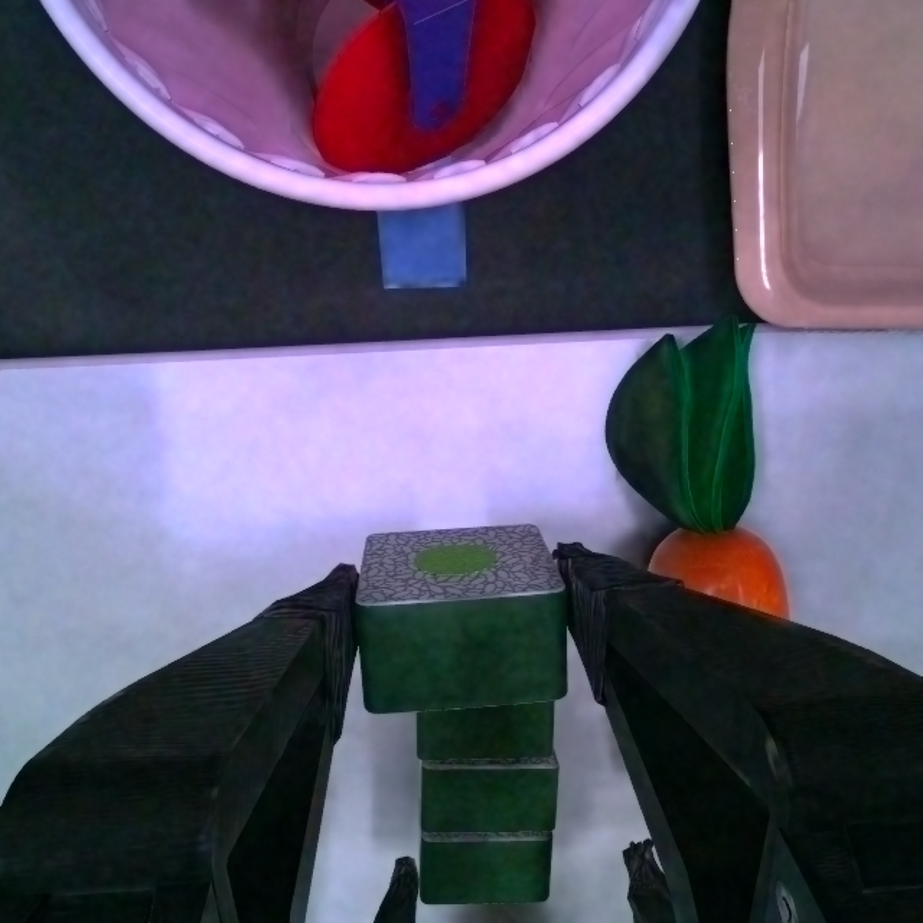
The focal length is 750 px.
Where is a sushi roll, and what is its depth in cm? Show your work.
Pixel: (525, 858)
Edge pixels: (420, 851), (552, 851)
Size in the image = 552 - 420 = 132 px
Physical size ≈ 3.7 cm
Distance from the camera = focal length × physical size / size in the image = 750 × 3.7 / 132 = 21.0 cm
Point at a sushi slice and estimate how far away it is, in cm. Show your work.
Pixel: (457, 786)
Edge pixels: (419, 793), (557, 790)
Size in the image = √((557 - 419)² + (793 - 790)²) = 138 px
Physical size ≈ 3.8 cm
Distance from the camera = focal length × physical size / size in the image = 750 × 3.8 / 138 = 20.7 cm
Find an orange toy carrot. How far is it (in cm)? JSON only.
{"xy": [705, 395], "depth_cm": 19.9}
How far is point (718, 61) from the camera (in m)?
0.207
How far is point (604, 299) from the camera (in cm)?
22.0
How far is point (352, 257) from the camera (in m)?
0.213
